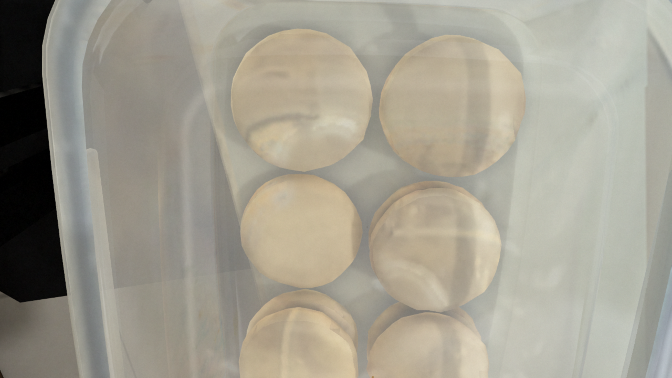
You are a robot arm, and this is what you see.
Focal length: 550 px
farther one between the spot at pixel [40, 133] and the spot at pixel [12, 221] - the spot at pixel [40, 133]
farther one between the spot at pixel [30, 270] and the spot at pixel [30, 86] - the spot at pixel [30, 270]
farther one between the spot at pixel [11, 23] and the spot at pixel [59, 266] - the spot at pixel [59, 266]
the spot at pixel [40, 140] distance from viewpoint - 90.0cm
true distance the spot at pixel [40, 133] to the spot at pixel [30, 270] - 25.8cm
